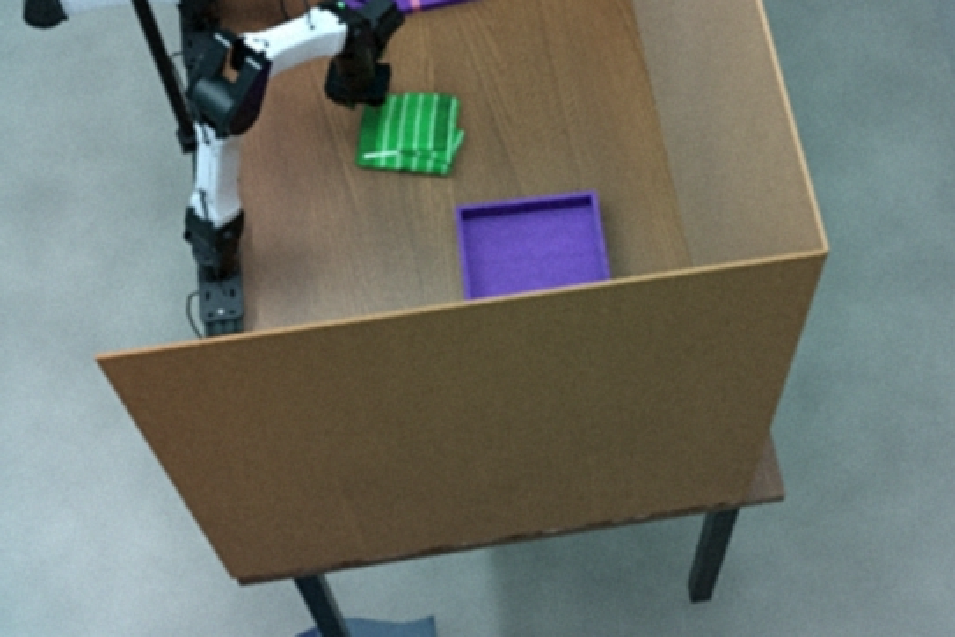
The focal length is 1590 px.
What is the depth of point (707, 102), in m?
2.282
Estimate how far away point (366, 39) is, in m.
2.461
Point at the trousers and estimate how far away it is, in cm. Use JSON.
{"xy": [405, 125], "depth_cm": 270.4}
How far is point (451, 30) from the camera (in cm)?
283.4
